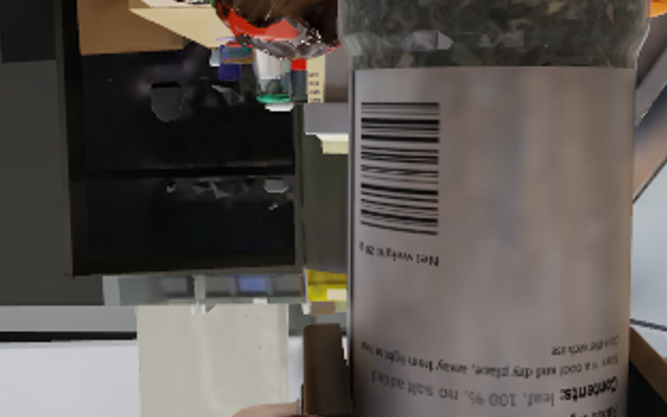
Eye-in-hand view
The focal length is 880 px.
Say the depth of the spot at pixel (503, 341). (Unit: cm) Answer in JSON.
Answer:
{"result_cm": 12.7}
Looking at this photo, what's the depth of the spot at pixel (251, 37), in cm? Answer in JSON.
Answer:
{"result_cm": 41.5}
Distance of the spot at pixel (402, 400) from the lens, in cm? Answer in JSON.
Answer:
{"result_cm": 13.4}
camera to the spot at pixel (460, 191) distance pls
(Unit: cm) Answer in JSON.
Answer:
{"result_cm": 12.5}
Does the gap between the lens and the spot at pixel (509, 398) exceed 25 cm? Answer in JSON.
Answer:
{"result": false}
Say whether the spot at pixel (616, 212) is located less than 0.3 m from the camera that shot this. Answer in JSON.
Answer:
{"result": true}
